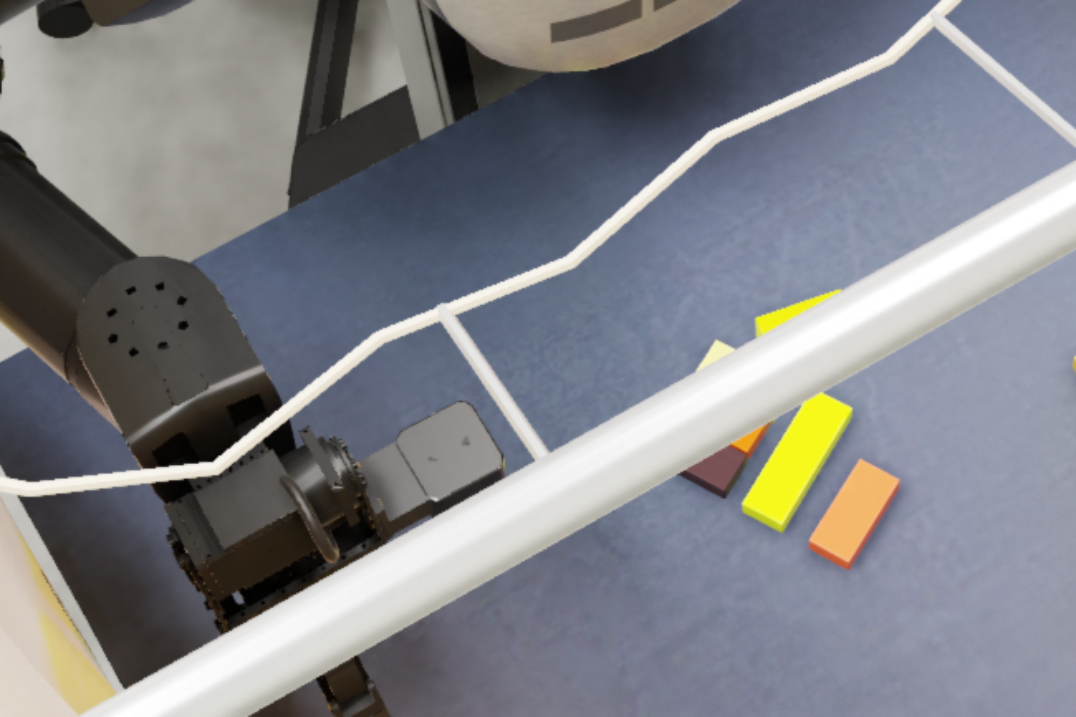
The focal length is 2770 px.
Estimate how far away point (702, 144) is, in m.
0.744
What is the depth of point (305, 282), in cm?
181.7
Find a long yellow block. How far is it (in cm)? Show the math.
Position in the image: (778, 502)
Edge pixels: (760, 521), (834, 399)
Span in the image = sqrt((834 - 760)**2 + (521 - 399)**2) = 143 px
Actual span ~ 9.2 cm
Distance from the camera = focal length * actual span / span in the image = 2770 * 9.2 / 143 = 178.2 cm
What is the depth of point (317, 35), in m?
2.661
